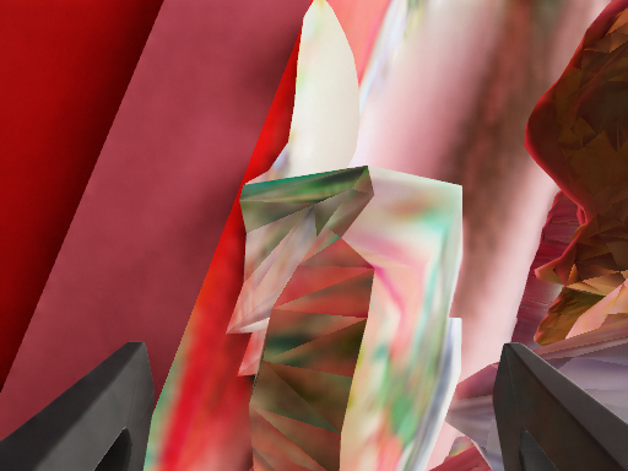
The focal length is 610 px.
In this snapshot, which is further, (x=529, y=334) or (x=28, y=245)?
(x=529, y=334)

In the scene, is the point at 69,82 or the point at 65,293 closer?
the point at 65,293

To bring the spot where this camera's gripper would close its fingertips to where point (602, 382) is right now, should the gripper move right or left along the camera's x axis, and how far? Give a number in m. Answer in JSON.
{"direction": "right", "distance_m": 0.070}

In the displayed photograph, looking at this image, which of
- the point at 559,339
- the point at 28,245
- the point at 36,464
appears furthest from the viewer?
the point at 559,339

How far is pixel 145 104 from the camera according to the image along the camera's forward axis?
15.8 centimetres

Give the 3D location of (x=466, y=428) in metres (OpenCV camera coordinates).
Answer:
(0.041, 0.051, 0.162)

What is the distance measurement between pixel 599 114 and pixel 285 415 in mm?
225

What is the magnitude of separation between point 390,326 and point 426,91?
0.157 metres

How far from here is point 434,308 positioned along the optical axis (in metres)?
0.099

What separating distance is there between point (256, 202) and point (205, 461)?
6.7cm

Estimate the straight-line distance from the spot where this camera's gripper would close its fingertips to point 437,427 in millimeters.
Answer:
28

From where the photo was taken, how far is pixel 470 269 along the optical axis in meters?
0.393

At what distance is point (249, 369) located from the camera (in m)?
0.149

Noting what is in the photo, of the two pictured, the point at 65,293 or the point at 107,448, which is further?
the point at 65,293

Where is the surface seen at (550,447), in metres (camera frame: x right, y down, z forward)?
(0.034, 0.030, 0.087)

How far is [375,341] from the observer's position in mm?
80

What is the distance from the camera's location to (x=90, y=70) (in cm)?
18.5

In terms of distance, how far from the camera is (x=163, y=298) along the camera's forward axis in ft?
0.463

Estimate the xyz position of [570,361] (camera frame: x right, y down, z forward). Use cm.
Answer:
(6.7, 3.3, 15.9)

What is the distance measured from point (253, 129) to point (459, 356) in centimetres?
6.9

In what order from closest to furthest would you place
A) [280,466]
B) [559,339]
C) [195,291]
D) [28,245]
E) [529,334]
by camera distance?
[280,466] < [195,291] < [28,245] < [559,339] < [529,334]

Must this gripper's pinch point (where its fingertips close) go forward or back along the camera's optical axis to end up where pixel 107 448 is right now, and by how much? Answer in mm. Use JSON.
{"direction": "back", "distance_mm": 22}

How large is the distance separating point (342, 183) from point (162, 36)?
0.080 metres

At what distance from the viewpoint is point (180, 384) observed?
13.7 centimetres

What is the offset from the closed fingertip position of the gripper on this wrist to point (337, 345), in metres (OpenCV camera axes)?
(0.001, -0.010, -0.031)

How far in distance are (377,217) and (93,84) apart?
0.122 metres

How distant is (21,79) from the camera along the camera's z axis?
196 millimetres
